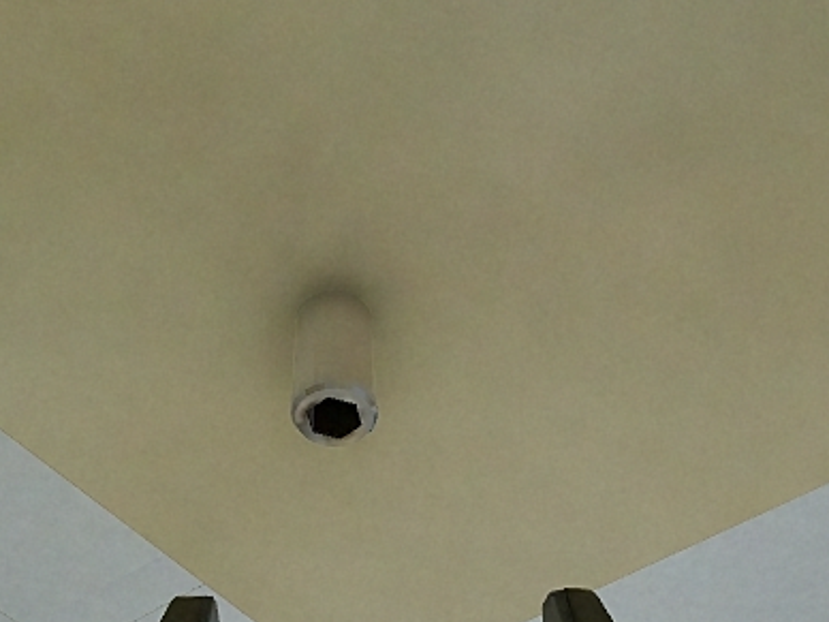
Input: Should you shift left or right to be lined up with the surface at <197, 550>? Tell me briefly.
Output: Looks like left.
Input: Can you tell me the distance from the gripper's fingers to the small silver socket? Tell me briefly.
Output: 1.3 inches away.
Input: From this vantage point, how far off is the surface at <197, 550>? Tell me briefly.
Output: Roughly 7.1 inches from the viewpoint.
